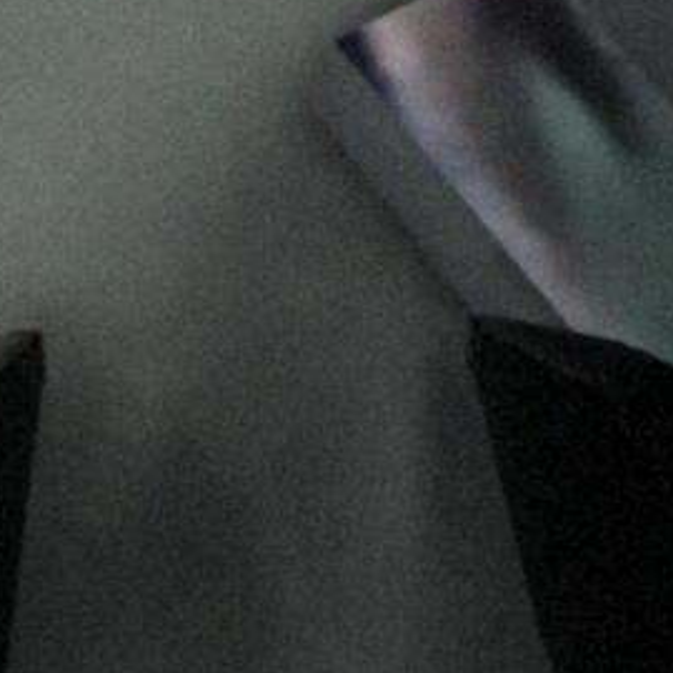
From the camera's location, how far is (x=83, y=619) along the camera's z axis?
10.4 cm

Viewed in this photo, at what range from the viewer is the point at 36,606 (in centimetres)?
10.3

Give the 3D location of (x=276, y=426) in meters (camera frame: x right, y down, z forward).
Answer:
(-0.007, 0.010, 0.115)

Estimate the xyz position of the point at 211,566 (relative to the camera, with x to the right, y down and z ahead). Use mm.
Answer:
(-14, 25, 108)

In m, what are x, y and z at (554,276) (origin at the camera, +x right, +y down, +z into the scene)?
(0.024, -0.007, 0.110)

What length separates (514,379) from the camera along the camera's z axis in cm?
9.2

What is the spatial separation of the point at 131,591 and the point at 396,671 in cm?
3.0

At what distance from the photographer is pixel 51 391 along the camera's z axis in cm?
11.0

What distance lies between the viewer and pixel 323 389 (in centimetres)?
11.7

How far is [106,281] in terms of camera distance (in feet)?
0.379

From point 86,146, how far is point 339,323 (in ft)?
0.131

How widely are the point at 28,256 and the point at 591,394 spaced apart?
0.229 feet

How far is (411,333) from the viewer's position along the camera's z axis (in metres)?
0.122

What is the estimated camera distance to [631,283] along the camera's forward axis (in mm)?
112

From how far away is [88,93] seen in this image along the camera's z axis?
123 millimetres

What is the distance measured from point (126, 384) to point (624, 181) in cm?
6.3
